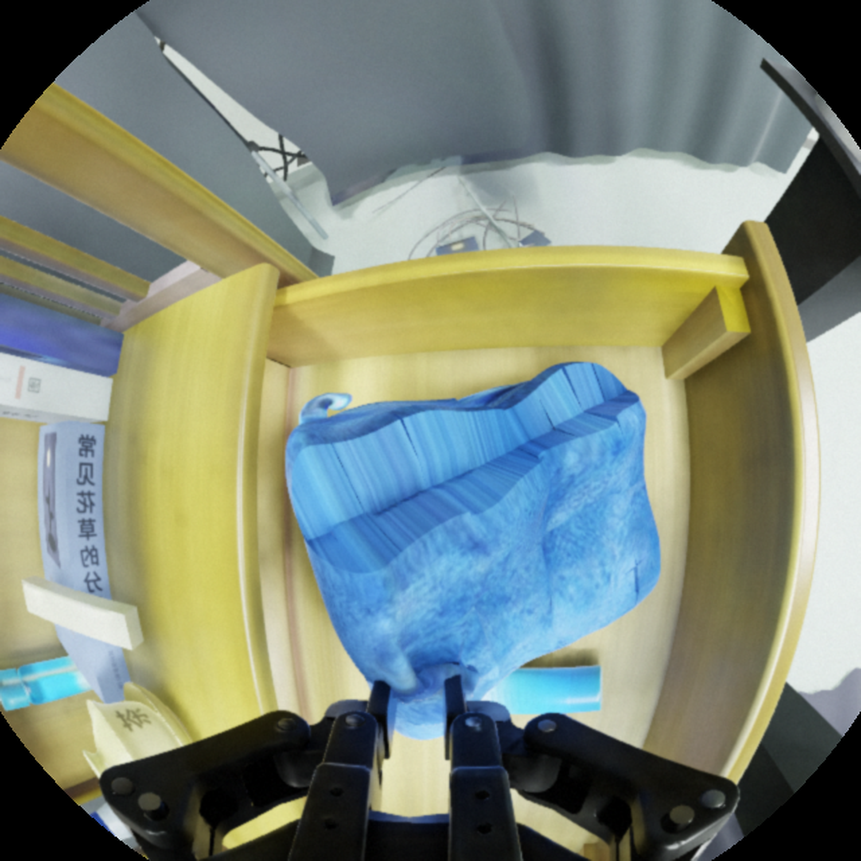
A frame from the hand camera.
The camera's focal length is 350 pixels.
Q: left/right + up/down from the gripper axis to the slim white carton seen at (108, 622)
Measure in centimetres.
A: Shift 23 centimetres left and 4 centimetres down.
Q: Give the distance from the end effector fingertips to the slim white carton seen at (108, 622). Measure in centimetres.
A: 24 centimetres away.
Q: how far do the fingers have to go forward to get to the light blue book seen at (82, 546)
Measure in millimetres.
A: I'd say 63 millimetres.
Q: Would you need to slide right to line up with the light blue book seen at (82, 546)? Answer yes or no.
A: No
